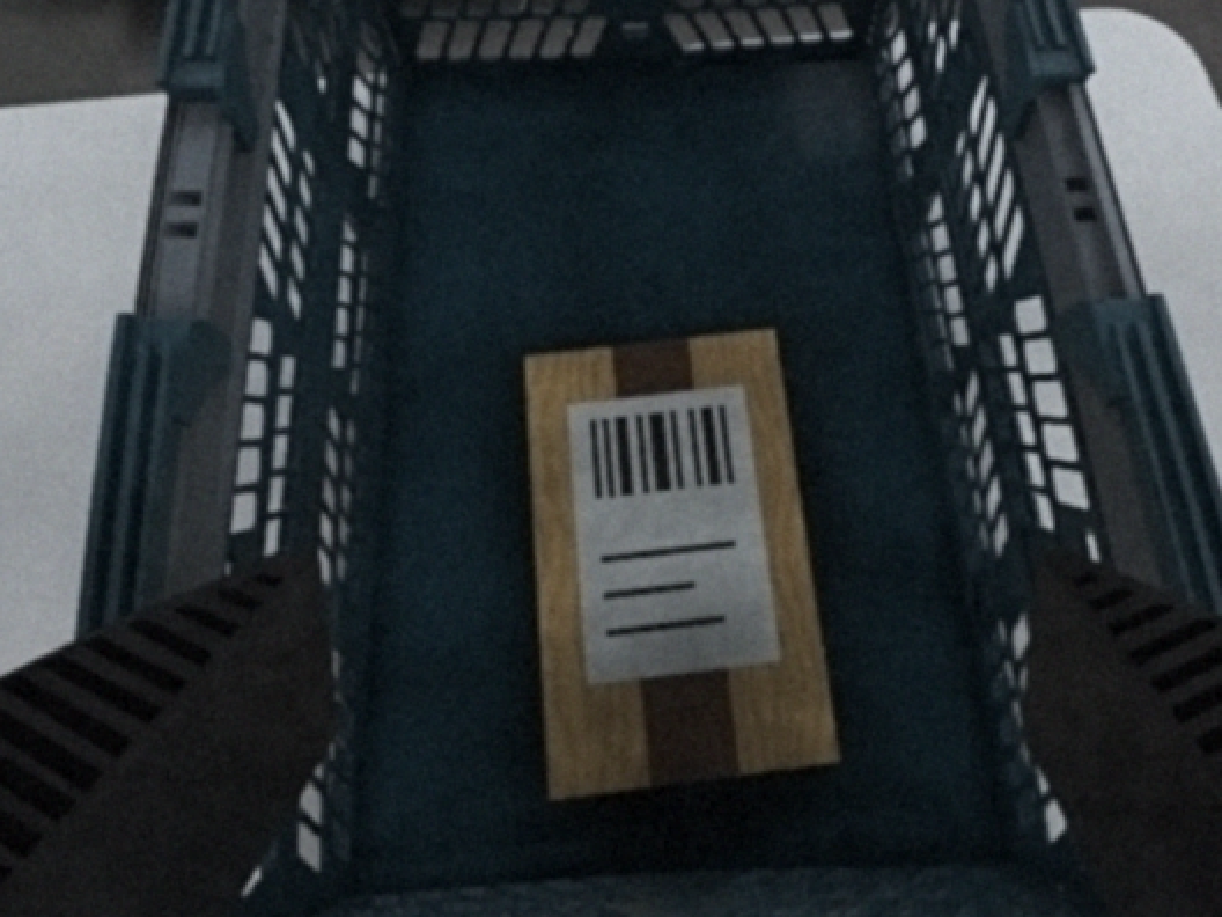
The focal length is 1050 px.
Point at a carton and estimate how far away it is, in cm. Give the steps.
Location: (739, 665)
Edge pixels: (638, 345), (694, 779)
Size in pixels = √((694 - 638)² + (779 - 345)²) = 438 px
Actual size ≈ 13.4 cm
Depth = focal length × actual size / size in pixels = 1050 × 13.4 / 438 = 32.1 cm
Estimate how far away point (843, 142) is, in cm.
41.5
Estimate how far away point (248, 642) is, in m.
0.115
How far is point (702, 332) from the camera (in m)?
0.384
